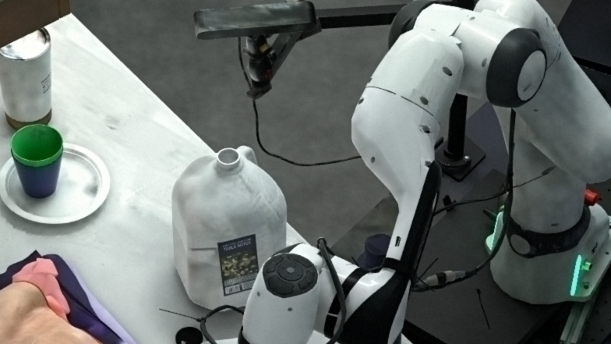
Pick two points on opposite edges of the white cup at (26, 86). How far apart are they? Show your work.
Actual span ≈ 7.8 cm
Endpoints: (1, 91), (51, 82)
Span in the image = sqrt((51 - 1)^2 + (91 - 82)^2) = 51 px
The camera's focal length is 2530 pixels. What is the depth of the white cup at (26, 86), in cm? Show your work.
Depth = focal length * actual span / span in the image = 2530 * 7.8 / 51 = 386.9 cm
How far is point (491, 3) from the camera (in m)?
3.378
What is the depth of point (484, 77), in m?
3.271
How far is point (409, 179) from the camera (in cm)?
318.1
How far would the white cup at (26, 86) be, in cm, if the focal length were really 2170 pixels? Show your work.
Depth = focal length * actual span / span in the image = 2170 * 7.8 / 51 = 331.9 cm
